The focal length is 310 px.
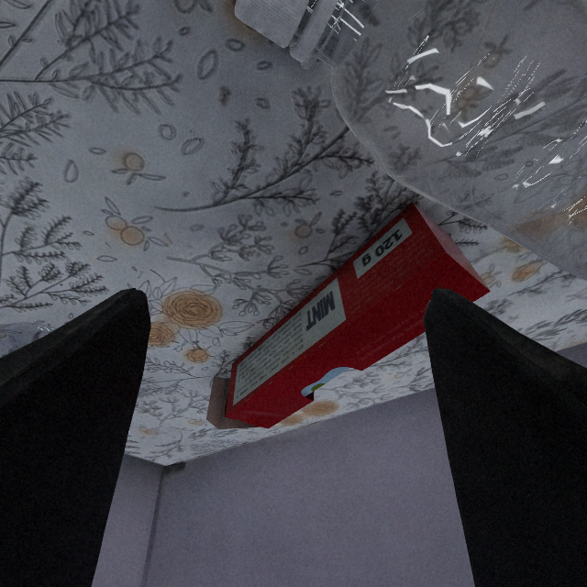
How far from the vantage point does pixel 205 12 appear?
10.9 cm

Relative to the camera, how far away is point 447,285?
0.486 ft

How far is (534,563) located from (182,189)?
0.168 m

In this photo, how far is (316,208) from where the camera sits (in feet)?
0.551

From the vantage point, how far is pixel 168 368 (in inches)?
10.41

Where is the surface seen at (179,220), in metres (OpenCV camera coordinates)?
(-0.061, -0.039, 0.166)

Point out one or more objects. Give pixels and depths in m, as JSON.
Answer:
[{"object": "red toothpaste box", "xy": [308, 347], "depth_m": 0.186}]

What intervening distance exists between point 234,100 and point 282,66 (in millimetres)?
23

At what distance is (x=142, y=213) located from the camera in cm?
16.1

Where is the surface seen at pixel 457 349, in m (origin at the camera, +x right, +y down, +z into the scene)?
(0.037, 0.013, 0.070)

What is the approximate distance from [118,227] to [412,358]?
25.5 cm

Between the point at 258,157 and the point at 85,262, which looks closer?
the point at 258,157

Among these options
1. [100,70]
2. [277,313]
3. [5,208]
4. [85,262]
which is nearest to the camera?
[100,70]

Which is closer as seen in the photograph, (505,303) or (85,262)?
(85,262)

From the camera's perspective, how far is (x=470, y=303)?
74mm

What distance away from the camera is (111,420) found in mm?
68

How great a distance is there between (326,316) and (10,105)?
170 millimetres

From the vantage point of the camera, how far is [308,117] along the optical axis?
136 mm
